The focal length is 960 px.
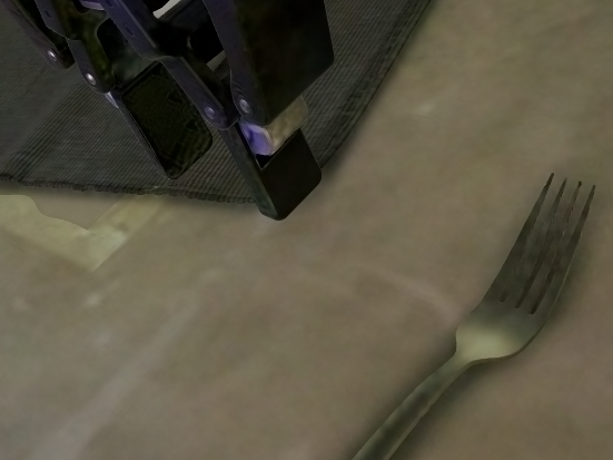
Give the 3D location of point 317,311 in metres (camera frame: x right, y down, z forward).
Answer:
(0.004, 0.031, 0.361)

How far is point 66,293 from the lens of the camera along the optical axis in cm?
43.3

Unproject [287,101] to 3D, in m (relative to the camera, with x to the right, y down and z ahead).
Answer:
(-0.005, -0.032, 0.238)

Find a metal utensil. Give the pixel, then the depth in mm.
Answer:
(515, 326), 317 mm

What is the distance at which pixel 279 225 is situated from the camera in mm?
408

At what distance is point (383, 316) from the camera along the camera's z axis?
346 mm

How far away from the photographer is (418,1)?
0.49 metres

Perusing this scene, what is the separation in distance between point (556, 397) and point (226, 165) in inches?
8.27

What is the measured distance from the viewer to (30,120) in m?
0.57

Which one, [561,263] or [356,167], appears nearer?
[561,263]

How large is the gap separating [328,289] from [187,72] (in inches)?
5.56

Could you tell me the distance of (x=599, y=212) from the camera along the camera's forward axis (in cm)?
34.1

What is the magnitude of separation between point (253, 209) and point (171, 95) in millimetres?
118

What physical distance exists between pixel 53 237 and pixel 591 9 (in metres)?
0.28

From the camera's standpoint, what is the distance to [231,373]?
0.35 m

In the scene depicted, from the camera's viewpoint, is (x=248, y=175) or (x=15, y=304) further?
(x=15, y=304)

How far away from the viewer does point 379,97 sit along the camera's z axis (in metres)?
0.45

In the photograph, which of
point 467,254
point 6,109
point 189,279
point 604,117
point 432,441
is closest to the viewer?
point 432,441
